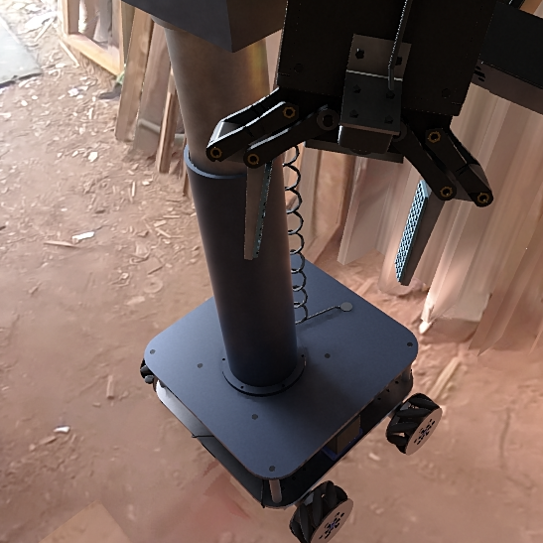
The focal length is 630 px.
Query: In three-dimensional space, how far apart are pixel (330, 464) and pixel (329, 344)? Tell me briefly.
Result: About 0.9 ft apart.
Query: So how far away from us is pixel (329, 344) in this picture? Answer in a sentence.
Result: The depth is 4.7 ft.
Query: Would pixel (232, 401) be more than 2 ft from the camera in this shot?
Result: yes
Query: Check which of pixel (478, 166) and pixel (258, 266) is farther from the camera. Tell me briefly.
Result: Probably pixel (258, 266).
Query: how far is pixel (478, 166) from pixel (437, 413) in real life
Tell me briefly.
Result: About 3.9 ft apart.
